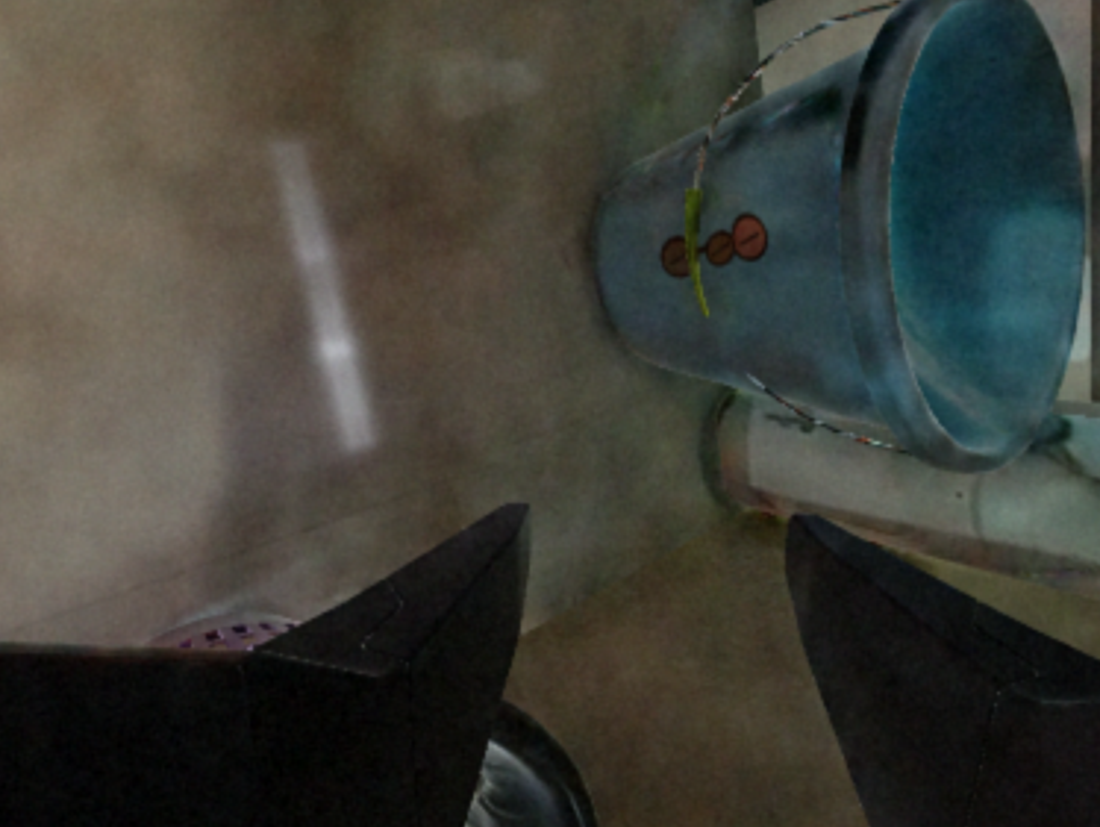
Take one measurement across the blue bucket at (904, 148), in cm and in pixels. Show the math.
Actual span: about 33.7 cm
Opposite edges: (709, 126), (1084, 268)
Span in pixels = sqrt((1084 - 709)^2 + (268 - 126)^2) = 401 px
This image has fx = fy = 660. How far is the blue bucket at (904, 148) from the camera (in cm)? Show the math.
Distance from the camera = focal length * actual span / span in pixels = 660 * 33.7 / 401 = 55.5 cm
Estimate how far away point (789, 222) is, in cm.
42.6
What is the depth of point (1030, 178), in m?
0.557
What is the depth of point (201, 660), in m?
0.037
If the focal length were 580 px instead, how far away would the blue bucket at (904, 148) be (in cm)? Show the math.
Distance from the camera = focal length * actual span / span in pixels = 580 * 33.7 / 401 = 48.7 cm
